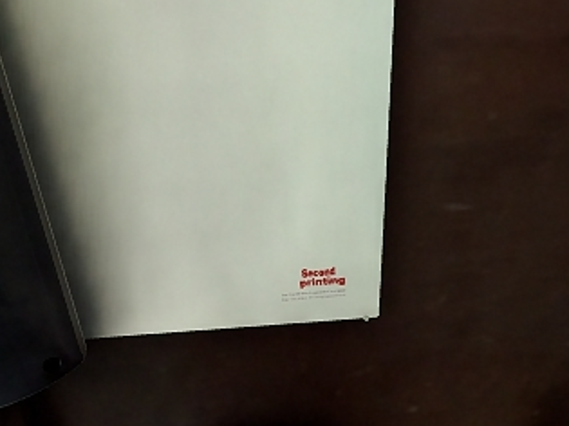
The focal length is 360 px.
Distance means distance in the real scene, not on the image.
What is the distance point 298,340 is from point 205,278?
41 millimetres

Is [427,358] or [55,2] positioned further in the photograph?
[427,358]

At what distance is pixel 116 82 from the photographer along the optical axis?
99 mm

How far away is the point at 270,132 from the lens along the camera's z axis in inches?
4.09

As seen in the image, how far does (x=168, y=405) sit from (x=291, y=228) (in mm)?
83

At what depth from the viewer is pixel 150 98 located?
0.100 m

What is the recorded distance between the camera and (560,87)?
117 millimetres

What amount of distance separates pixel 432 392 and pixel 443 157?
3.35 inches

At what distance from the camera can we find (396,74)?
11.2 centimetres

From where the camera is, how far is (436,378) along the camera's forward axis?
13.0 cm

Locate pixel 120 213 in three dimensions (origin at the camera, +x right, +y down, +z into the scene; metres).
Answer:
(-0.048, 0.002, 0.104)

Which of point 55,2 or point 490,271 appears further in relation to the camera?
point 490,271

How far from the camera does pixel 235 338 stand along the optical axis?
120mm

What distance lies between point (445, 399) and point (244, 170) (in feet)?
0.374

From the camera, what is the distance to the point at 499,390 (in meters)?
0.133

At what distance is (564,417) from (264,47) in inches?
6.77

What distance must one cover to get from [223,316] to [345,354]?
4.8 centimetres

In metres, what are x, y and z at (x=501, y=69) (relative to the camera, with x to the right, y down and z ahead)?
(0.058, -0.035, 0.114)

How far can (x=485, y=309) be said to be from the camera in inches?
4.98

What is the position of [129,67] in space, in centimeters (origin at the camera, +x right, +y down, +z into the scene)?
(-4.0, -3.4, 9.9)
